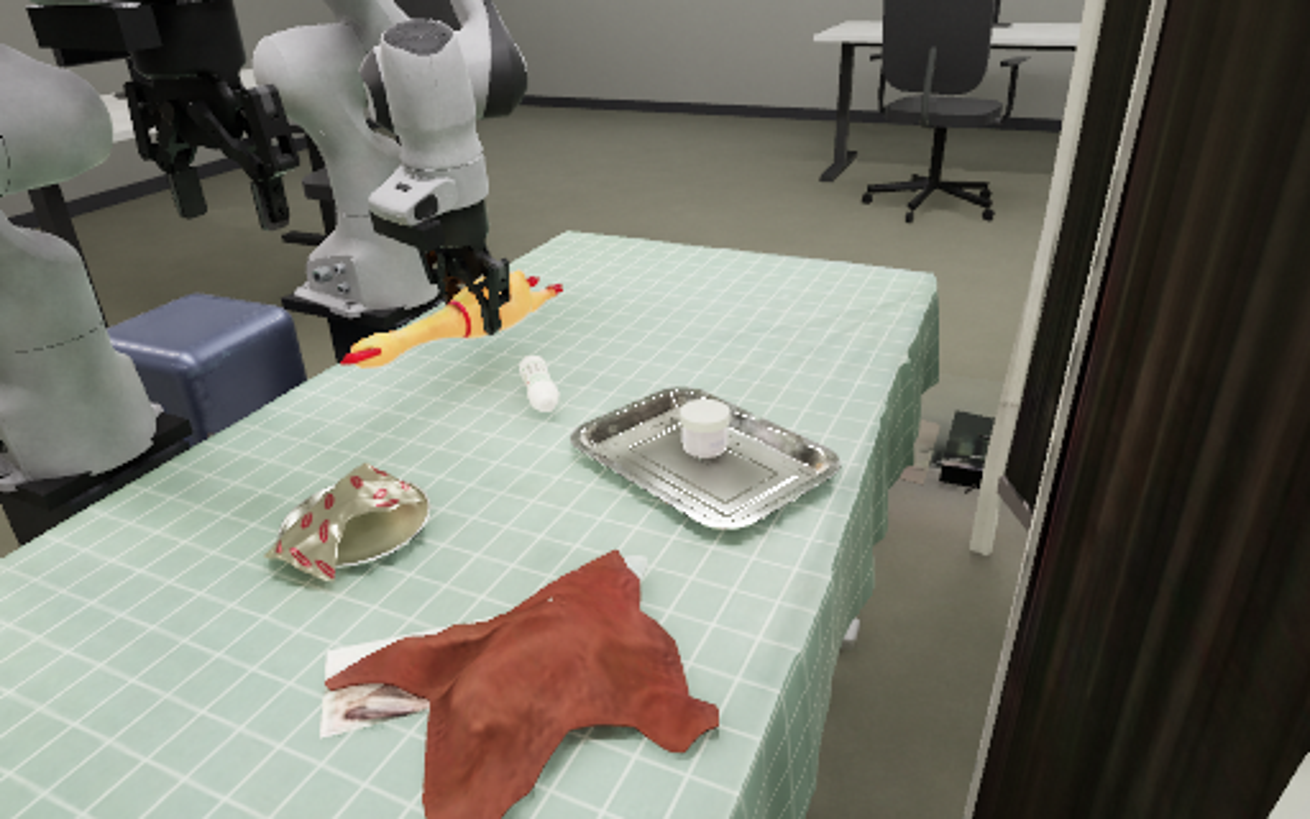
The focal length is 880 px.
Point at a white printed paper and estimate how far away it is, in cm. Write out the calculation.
Position in the image: (359, 702)
Edge pixels: (322, 711), (429, 705)
Size in pixels = sqrt((429 - 322)**2 + (711 - 705)**2) = 107 px
Actual size ~ 7.7 cm
Depth = focal length * actual size / size in pixels = 880 * 7.7 / 107 = 63.3 cm
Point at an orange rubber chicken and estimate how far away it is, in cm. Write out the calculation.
Position in the image: (459, 310)
Edge pixels: (362, 368), (480, 309)
Size in pixels = sqrt((480 - 362)**2 + (368 - 309)**2) = 132 px
Actual size ~ 15.9 cm
Depth = focal length * actual size / size in pixels = 880 * 15.9 / 132 = 106.0 cm
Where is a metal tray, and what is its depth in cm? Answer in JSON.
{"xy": [771, 469], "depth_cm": 91.4}
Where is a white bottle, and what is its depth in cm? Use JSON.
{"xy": [533, 367], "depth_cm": 107.6}
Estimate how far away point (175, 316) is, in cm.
126.4
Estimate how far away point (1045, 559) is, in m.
0.867
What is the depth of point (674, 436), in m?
0.981
